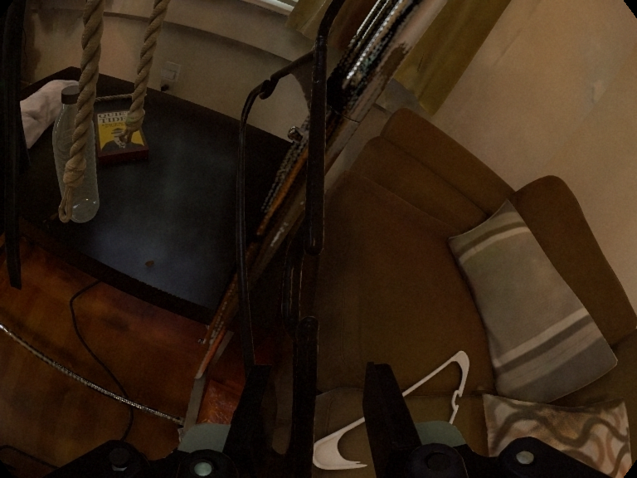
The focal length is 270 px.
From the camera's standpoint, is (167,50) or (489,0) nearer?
(489,0)

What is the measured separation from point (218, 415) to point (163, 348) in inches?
9.43

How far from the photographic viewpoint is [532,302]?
52.0 centimetres

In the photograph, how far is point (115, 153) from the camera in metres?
0.375

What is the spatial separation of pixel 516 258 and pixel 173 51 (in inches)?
57.28

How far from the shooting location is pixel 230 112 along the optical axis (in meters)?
1.025

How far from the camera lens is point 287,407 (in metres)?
0.475

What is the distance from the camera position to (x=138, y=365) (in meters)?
0.548

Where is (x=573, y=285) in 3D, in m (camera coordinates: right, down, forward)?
(0.765, 0.138, 0.532)

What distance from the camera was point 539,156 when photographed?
105.5 centimetres

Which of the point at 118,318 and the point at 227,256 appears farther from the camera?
the point at 118,318

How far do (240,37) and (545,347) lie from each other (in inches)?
53.20

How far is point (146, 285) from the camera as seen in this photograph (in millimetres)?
303

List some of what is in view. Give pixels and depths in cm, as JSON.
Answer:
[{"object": "white hanger", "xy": [328, 454], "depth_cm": 26.3}, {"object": "striped grey pillow", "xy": [524, 336], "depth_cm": 48.5}, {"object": "beige rope", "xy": [72, 176], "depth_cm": 11.8}, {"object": "black hanger", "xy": [302, 334], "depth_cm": 8.1}]

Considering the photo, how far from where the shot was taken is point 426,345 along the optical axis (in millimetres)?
448

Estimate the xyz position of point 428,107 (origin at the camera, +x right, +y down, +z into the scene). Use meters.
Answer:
(0.404, -0.483, 0.842)

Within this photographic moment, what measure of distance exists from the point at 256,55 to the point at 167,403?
3.942ft

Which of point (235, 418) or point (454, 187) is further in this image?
point (454, 187)
